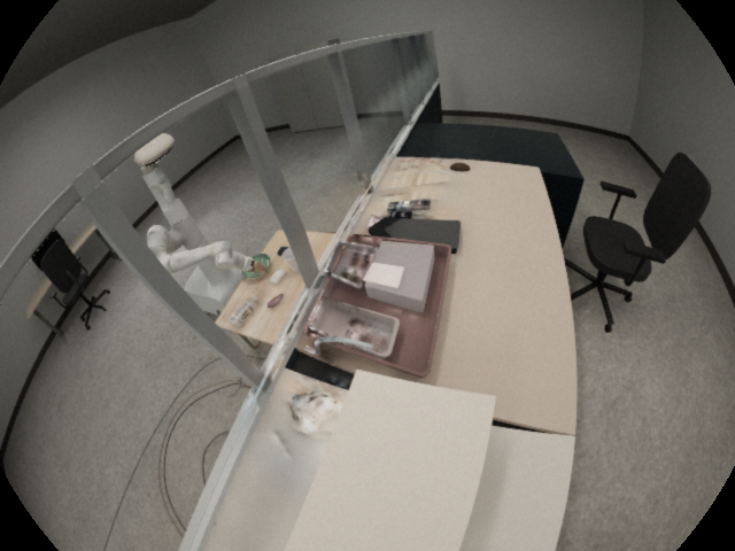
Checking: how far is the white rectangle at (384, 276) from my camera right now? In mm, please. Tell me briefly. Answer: 877mm from the camera.
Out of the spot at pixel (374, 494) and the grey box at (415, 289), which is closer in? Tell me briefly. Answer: The spot at pixel (374, 494) is closer.
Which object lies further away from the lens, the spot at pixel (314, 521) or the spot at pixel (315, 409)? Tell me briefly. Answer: The spot at pixel (315, 409), it's more distant.
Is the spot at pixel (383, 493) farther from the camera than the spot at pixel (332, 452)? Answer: No.
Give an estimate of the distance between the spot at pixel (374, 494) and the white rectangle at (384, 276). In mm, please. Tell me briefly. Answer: About 617mm.
